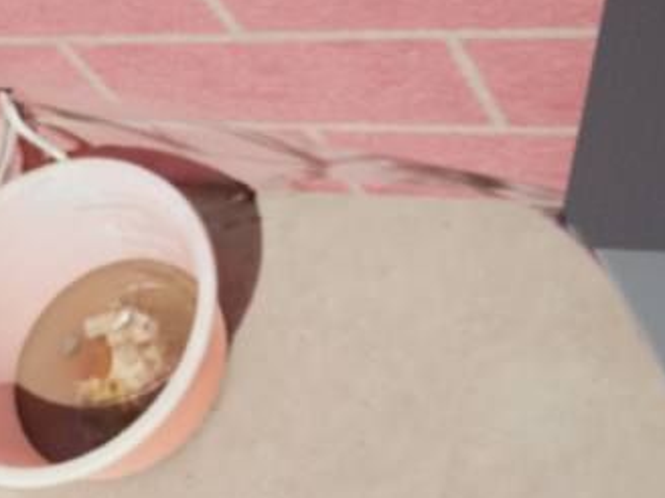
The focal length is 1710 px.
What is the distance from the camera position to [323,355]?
2298 mm

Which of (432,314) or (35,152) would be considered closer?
(432,314)

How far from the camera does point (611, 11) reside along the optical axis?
172.5cm

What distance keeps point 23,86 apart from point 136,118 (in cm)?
16.1

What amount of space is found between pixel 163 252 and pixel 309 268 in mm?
219

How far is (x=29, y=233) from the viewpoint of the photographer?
242.4cm

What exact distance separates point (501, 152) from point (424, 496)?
44.4cm

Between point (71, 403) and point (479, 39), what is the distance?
842mm

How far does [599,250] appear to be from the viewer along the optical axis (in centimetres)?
168.9

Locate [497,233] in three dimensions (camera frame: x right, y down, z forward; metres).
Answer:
(0.218, -0.020, 2.279)

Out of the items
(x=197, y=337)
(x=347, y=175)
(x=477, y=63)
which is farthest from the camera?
(x=347, y=175)

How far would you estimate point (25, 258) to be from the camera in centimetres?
244.2

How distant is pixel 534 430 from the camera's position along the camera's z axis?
84.19 inches

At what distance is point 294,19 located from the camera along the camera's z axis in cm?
198.2

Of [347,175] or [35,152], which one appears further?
[35,152]

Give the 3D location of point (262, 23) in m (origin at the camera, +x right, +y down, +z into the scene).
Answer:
(-0.082, -0.265, 2.007)

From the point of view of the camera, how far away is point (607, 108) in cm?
167.6
